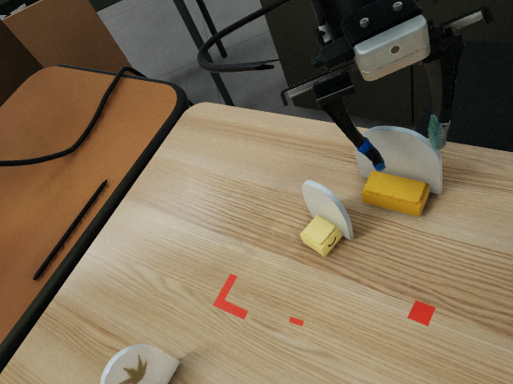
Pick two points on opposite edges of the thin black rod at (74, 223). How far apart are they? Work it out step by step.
Physical size ≈ 17.2 cm
Edge pixels: (34, 279), (107, 179)
Size in the image = √((107 - 34)² + (279 - 179)²) = 124 px
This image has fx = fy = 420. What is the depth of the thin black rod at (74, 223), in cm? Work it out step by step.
Distance = focal length · physical size / size in the image = 420 · 17.2 / 124 = 58.3 cm
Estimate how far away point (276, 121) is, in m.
0.602
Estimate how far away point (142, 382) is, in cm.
41.4
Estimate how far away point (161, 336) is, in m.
0.480
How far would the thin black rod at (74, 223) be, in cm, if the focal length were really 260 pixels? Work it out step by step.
Distance = focal length · physical size / size in the image = 260 · 17.2 / 124 = 36.1 cm
